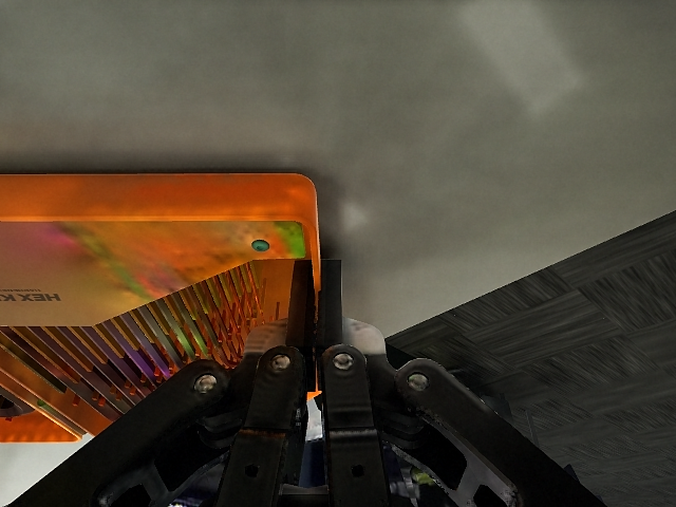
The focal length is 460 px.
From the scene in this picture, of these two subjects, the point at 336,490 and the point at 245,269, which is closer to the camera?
the point at 336,490

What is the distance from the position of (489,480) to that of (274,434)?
0.047m

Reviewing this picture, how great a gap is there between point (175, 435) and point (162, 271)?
0.047 metres

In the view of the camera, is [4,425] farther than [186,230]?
Yes

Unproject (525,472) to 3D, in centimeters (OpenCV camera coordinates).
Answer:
(3.9, 4.5, 9.6)

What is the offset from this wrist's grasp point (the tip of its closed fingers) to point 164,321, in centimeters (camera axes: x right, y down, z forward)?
(-5.5, 1.5, 0.4)

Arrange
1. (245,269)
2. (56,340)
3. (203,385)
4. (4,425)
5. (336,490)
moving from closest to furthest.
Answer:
(336,490)
(203,385)
(245,269)
(56,340)
(4,425)

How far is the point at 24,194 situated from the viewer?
120 millimetres

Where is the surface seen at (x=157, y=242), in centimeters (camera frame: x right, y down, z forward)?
(-4.8, -0.3, 12.3)

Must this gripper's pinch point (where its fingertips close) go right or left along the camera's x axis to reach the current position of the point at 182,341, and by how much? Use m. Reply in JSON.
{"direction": "left", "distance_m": 0.052}

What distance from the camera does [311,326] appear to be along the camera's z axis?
0.130 meters

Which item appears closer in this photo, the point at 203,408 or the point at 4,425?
the point at 203,408

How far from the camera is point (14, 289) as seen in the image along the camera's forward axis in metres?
0.141

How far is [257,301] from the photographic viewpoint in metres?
0.152

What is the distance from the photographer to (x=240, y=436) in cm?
9.7

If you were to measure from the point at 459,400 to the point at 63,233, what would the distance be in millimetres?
108

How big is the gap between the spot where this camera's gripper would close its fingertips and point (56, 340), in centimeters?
10.1

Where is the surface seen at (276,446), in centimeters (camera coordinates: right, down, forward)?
(-1.3, 4.0, 9.5)

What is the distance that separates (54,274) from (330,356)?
8.4 centimetres

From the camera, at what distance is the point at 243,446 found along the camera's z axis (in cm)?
9.5

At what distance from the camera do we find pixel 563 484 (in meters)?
0.094

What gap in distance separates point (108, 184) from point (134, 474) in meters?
0.071

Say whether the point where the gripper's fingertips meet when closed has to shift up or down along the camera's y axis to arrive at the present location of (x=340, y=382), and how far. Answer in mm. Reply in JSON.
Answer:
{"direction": "down", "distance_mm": 22}

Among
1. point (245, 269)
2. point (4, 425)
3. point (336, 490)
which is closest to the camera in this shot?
point (336, 490)

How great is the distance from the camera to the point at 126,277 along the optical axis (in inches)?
5.33

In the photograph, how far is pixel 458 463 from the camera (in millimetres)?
119

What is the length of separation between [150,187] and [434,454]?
102 millimetres
